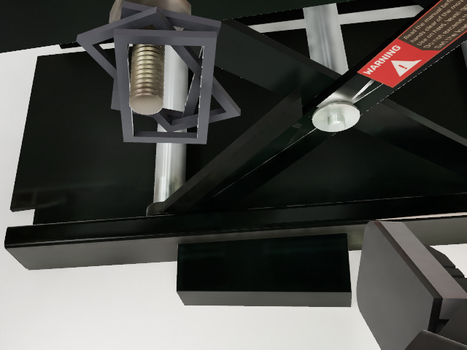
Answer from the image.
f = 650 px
### Teleop check — nudging the hand 14 centimetres forward, would it still be short of point 252,40?
A: Yes
B: No
A

### To center the gripper on point 78,279, go left or right?
A: right
B: left
B

### So is point 252,40 left of the fingers, or right of them?
A: right
B: left
A

### What is the remaining forward travel for the fingers to reach point 78,279?
A: 30.2 centimetres
B: 60.8 centimetres
C: 15.0 centimetres
D: 7.4 centimetres
A

